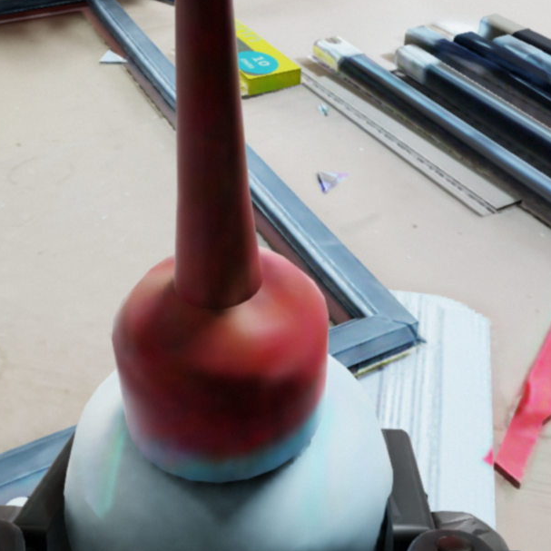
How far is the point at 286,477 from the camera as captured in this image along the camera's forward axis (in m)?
0.114

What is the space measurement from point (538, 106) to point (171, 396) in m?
0.483

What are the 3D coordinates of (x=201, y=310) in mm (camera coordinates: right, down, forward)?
(-9, 4, 104)

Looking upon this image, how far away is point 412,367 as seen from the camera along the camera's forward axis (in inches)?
14.45

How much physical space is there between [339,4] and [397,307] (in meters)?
0.441

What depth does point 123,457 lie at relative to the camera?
0.118m

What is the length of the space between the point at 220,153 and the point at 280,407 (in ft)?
0.115

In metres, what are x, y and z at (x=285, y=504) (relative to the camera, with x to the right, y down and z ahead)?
(0.002, 0.031, 0.113)

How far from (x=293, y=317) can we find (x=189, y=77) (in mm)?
36

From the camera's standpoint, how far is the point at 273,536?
0.367 feet

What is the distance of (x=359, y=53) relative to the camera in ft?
2.009

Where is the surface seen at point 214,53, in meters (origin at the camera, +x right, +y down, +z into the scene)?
(-0.007, -0.024, 0.085)

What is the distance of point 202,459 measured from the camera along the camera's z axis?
0.109m

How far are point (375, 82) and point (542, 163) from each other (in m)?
0.143

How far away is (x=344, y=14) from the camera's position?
2.323 feet

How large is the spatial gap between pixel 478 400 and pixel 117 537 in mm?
261

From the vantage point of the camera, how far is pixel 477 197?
0.476 meters

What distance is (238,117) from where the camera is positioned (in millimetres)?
91
